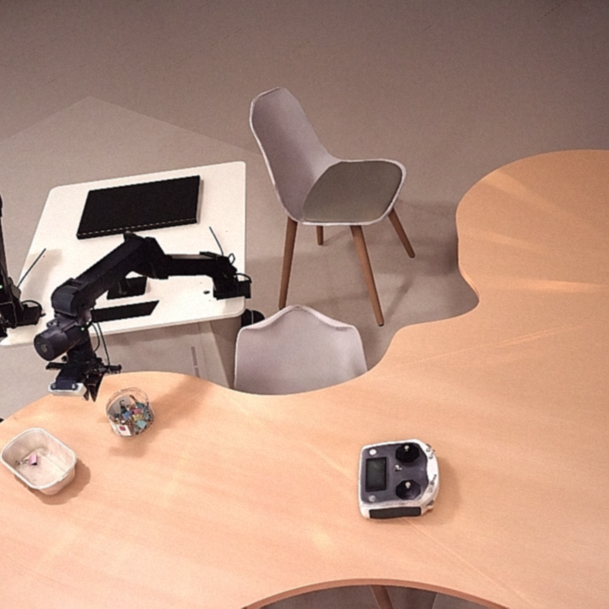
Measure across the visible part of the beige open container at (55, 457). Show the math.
Actual span ~ 11.8 cm
Edges: (23, 481), (58, 439)
Span in pixels = sqrt((58 - 23)**2 + (481 - 439)**2) = 55 px
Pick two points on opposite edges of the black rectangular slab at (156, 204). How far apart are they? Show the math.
Actual span ~ 38.1 cm
Edges: (82, 215), (199, 199)
Span in pixels = sqrt((199 - 82)**2 + (215 - 199)**2) = 118 px
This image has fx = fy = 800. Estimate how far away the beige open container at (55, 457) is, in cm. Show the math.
Depth = focal length * actual span / span in pixels = 800 * 11.8 / 55 = 171.6 cm
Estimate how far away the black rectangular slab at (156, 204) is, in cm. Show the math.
Depth = focal length * actual span / span in pixels = 800 * 38.1 / 118 = 258.3 cm
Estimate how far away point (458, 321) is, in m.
2.044
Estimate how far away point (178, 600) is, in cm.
152.9
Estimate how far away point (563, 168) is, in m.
2.535
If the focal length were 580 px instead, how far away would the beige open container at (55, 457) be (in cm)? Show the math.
Depth = focal length * actual span / span in pixels = 580 * 11.8 / 55 = 124.4 cm
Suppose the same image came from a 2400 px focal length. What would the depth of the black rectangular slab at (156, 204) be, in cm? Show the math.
Depth = focal length * actual span / span in pixels = 2400 * 38.1 / 118 = 774.9 cm
